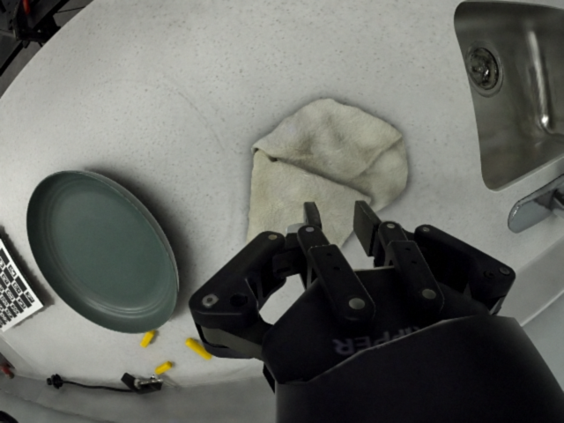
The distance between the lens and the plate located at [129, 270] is 30.7 centimeters.
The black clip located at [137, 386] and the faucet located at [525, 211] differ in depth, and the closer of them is the faucet.
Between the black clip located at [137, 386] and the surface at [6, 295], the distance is 35.0 centimeters.
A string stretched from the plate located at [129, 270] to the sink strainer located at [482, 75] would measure 71.7 centimeters.
